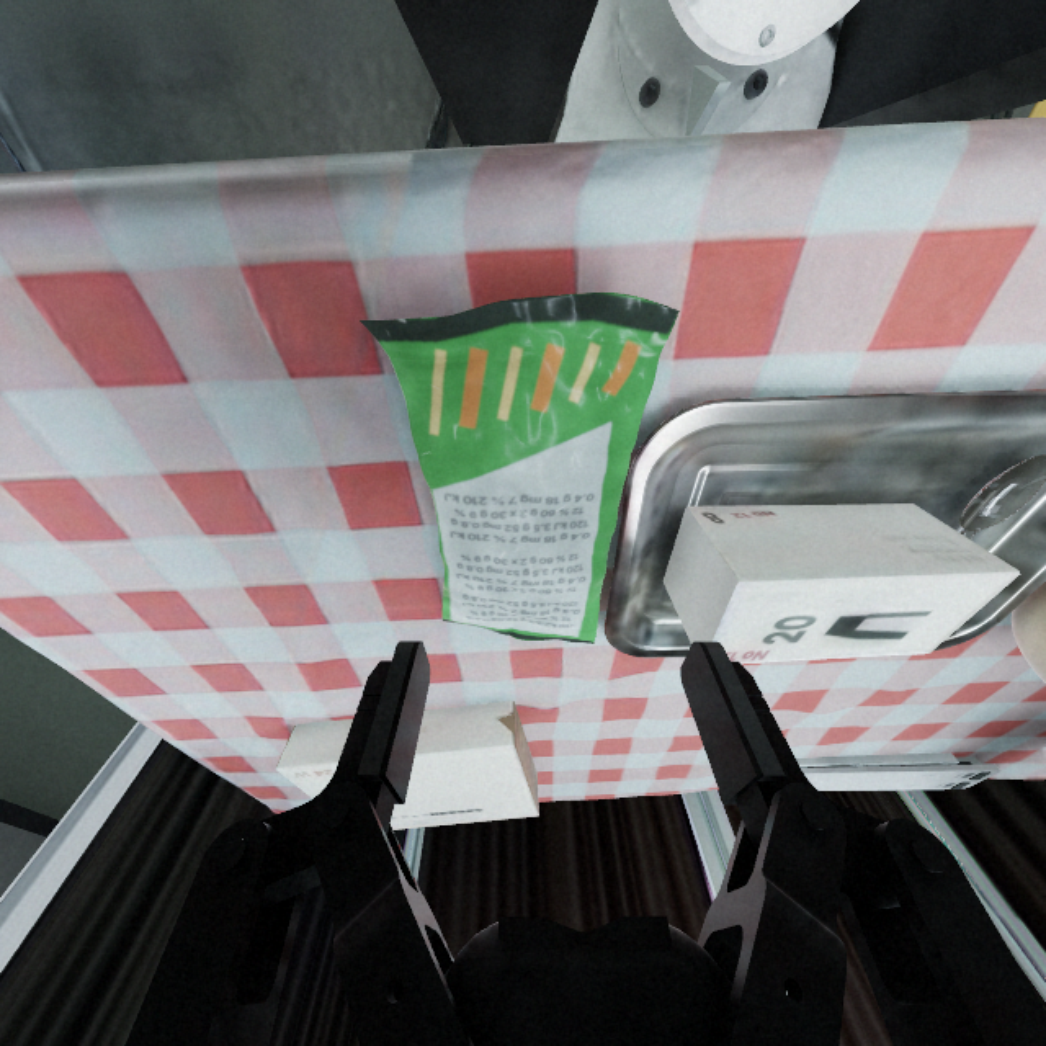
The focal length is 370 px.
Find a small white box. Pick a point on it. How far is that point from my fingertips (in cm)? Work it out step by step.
Where the fingertips would meet: at (555, 641), depth ≈ 12.5 cm
Small white box: at (914, 603), depth ≈ 16.4 cm
Ahead = object depth - fingertip depth = 16.4 - 12.5 = 3.9 cm
Right of the fingertips ≈ 16.4 cm
Down from the fingertips ≈ -0.4 cm
Distance = √(ahead² + right² + down²) = √(3.9² + 16.4² + (-0.4)²) = 16.9 cm
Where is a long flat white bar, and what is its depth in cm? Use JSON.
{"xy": [863, 777], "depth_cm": 41.1}
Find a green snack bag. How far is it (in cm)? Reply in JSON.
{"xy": [541, 375], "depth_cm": 12.1}
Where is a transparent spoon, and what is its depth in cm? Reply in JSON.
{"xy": [1017, 494], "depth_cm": 19.1}
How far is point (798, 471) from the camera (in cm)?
18.4
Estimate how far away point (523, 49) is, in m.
0.31
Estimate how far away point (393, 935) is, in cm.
6.1
